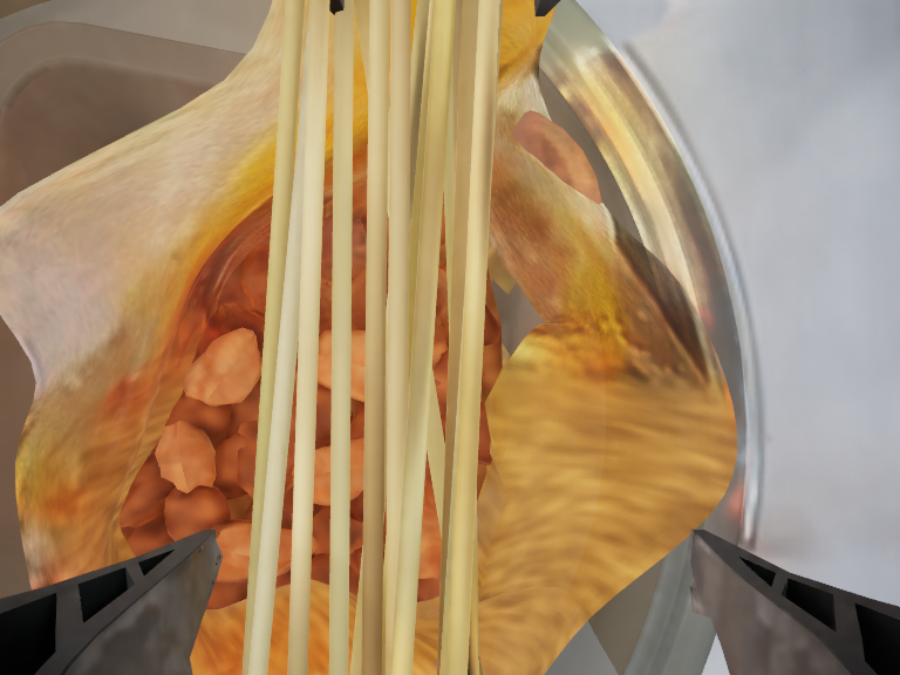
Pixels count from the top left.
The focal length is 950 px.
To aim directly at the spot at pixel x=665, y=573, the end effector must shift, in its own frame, down.
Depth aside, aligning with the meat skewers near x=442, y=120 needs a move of 0.2 cm to the left and 5.8 cm up.
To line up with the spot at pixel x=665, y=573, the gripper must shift right.
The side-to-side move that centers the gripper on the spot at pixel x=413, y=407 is 0.6 cm to the left.
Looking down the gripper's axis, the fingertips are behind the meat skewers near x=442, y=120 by 2.0 cm.
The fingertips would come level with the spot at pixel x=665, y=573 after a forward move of 16.3 cm.
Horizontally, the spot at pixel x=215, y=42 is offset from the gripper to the left.
